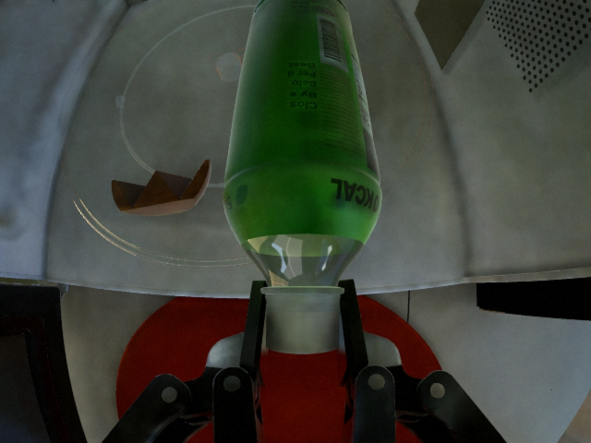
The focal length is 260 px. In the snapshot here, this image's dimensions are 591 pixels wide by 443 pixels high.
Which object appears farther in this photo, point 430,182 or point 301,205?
point 430,182

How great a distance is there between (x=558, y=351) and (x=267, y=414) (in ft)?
1.305

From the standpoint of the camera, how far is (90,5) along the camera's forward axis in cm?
19.3

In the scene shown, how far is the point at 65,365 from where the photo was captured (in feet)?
0.593

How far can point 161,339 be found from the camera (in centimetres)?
21.9

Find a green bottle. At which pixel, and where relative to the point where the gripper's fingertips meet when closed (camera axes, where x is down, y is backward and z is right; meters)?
(284, 142), offset (-0.056, 0.026, -0.006)

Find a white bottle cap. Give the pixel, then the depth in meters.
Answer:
[285,339], 0.083 meters

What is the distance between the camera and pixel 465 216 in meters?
0.189

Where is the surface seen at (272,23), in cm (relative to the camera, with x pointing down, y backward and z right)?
(-9.8, -10.6, -1.1)

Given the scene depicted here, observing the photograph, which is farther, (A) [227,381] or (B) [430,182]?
(B) [430,182]

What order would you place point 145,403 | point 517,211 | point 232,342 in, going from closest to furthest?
point 145,403
point 232,342
point 517,211

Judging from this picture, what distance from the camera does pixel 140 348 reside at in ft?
0.708

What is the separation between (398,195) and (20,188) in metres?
0.348

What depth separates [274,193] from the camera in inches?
3.15

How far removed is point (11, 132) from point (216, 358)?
0.944 ft

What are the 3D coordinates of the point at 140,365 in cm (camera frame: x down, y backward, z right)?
(14.9, -21.2, -15.9)

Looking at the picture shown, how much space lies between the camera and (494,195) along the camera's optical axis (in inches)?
5.95

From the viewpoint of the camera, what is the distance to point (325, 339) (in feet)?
0.274

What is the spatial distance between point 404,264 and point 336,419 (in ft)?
0.540
